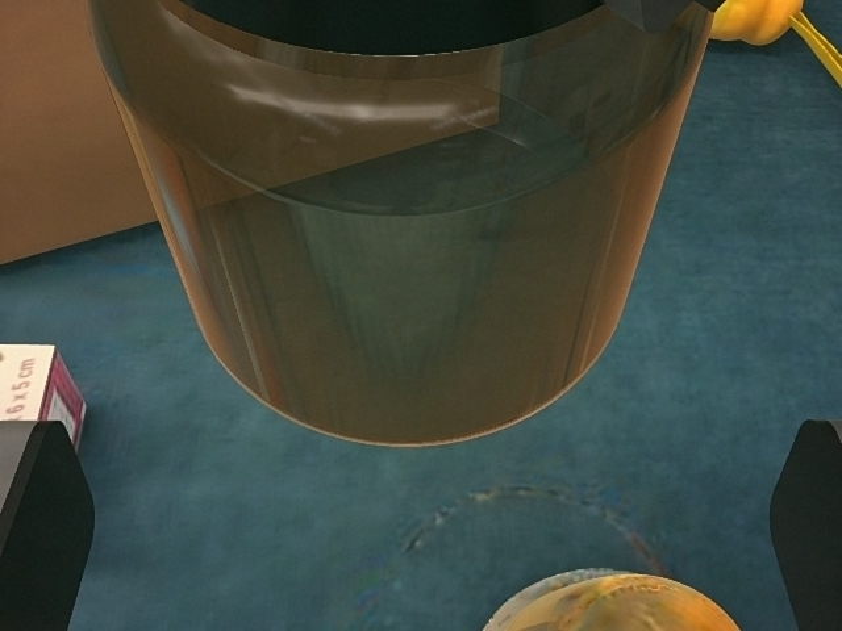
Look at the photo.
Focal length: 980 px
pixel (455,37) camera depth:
92 mm
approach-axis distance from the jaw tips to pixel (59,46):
205 mm
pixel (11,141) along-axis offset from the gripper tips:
207 mm
